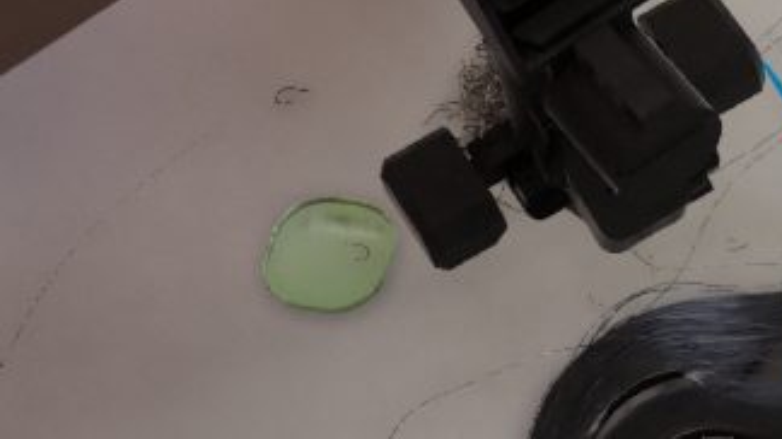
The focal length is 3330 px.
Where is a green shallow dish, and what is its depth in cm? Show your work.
Pixel: (302, 273)
Opposite edges: (268, 245), (390, 263)
Size in the image = sqrt((390 - 268)^2 + (263 - 245)^2) = 123 px
Actual size ≈ 6.7 cm
Distance = focal length * actual size / size in the image = 3330 * 6.7 / 123 = 181.4 cm
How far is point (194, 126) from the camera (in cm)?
178.0
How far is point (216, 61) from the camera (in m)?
1.804
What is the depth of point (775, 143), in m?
1.734
